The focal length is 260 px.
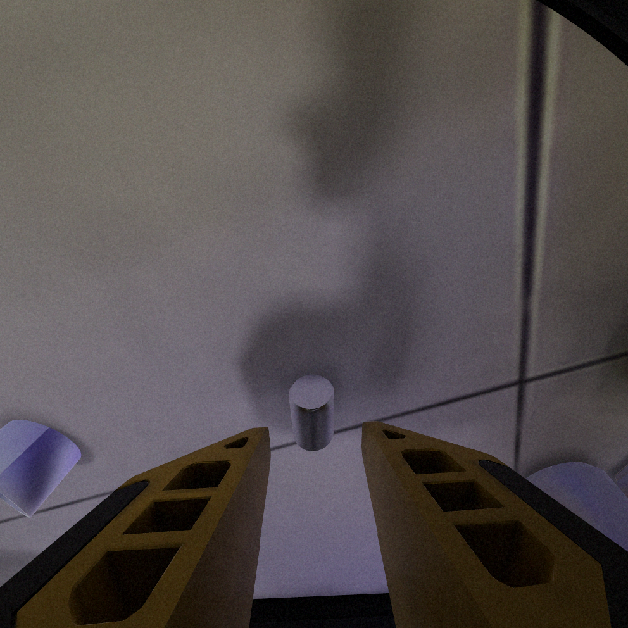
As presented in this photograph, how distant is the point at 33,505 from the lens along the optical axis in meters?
0.11

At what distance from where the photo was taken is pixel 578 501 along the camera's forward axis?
0.13 m

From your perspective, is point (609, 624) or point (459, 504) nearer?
point (609, 624)

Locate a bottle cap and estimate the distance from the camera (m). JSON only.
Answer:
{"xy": [8, 460], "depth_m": 0.106}

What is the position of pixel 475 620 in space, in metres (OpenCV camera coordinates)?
(0.020, 0.035, 0.034)

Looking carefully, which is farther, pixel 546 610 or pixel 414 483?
pixel 414 483

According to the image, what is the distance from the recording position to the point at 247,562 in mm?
68

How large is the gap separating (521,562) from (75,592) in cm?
6.5

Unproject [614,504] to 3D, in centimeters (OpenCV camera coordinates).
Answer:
(14.6, 8.8, 12.9)

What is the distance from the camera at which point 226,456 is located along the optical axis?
0.232 feet

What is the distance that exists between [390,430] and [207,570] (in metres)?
0.05

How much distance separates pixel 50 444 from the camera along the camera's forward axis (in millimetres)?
116

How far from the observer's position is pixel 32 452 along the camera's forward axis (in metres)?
0.11

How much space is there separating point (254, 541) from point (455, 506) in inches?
1.98

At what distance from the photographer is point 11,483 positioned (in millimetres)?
105

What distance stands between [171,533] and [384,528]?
5.1 cm

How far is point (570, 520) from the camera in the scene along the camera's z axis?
0.145 ft
